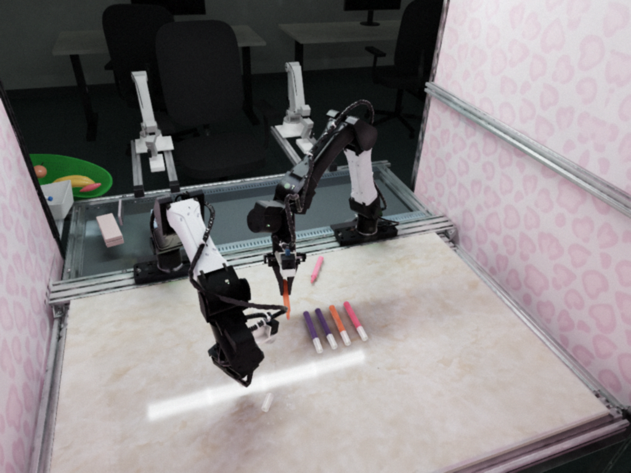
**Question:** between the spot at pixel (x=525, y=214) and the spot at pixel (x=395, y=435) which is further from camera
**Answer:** The spot at pixel (x=525, y=214).

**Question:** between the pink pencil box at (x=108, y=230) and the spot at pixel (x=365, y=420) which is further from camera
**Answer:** The pink pencil box at (x=108, y=230).

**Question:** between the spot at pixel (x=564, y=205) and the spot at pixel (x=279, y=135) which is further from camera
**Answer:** The spot at pixel (x=279, y=135).

